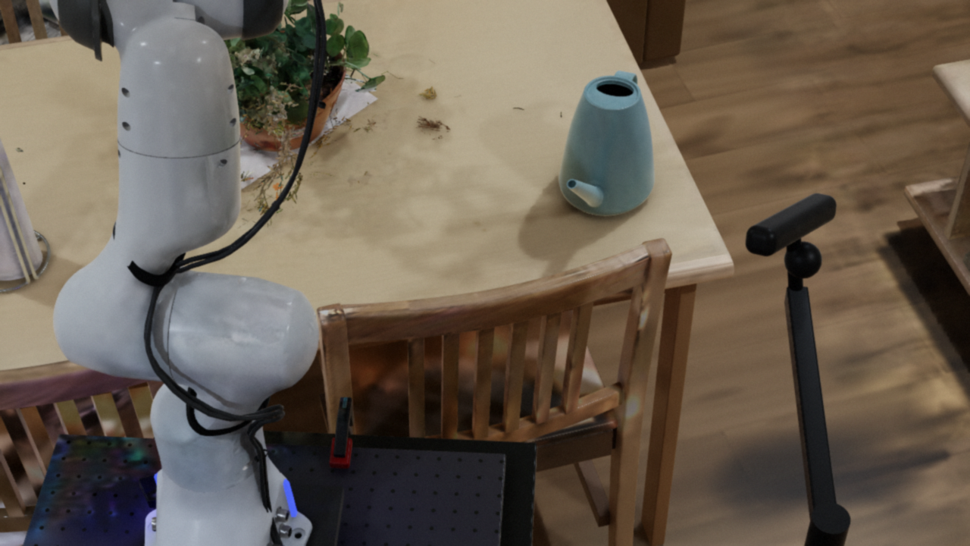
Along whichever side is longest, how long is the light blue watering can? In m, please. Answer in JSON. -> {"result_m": 0.19}
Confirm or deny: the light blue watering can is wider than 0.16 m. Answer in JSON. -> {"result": false}
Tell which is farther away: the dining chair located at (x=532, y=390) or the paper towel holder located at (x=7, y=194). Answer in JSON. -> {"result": "dining chair"}
